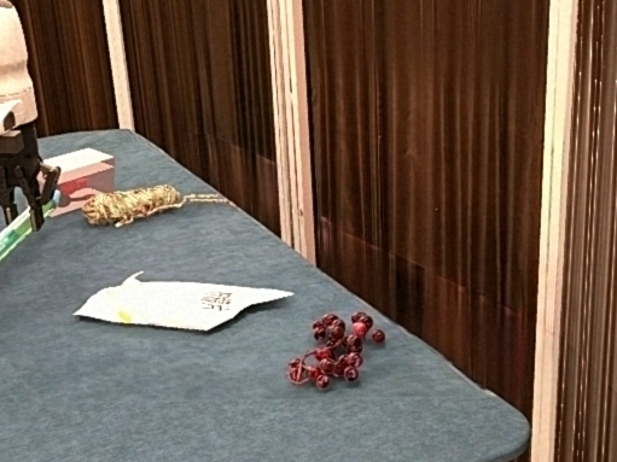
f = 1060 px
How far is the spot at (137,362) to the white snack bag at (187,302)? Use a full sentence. A string stretched from the spot at (137,362) to the white snack bag at (187,302) would measure 0.13 meters.
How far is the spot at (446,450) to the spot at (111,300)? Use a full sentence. A string stretched from the spot at (446,450) to the spot at (111,300) would measure 0.55 meters.
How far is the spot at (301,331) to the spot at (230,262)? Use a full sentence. A string stretched from the spot at (301,331) to the spot at (230,262) would measure 0.26 meters.
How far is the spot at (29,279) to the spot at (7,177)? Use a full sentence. A string stretched from the spot at (29,279) to the spot at (7,177) would measure 0.15 meters.
